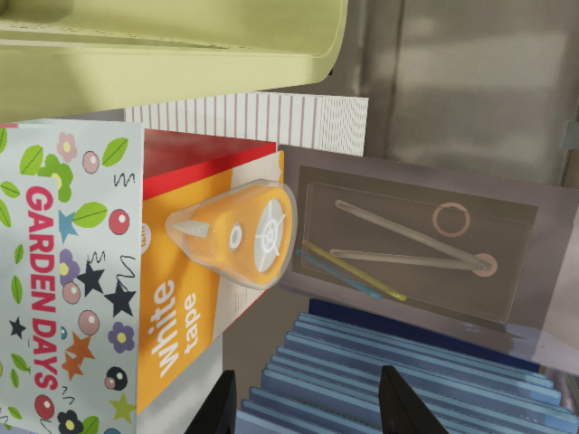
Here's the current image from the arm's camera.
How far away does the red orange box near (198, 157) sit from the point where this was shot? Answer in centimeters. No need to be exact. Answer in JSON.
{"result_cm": 23}
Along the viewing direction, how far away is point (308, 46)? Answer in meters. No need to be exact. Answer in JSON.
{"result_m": 0.17}
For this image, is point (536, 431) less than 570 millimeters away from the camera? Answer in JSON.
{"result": true}
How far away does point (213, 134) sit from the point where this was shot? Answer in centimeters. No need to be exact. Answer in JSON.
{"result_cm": 35}
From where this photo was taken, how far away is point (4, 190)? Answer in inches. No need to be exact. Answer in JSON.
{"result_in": 6}
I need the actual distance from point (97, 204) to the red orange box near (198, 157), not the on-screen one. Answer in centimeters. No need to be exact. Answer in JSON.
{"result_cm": 10}
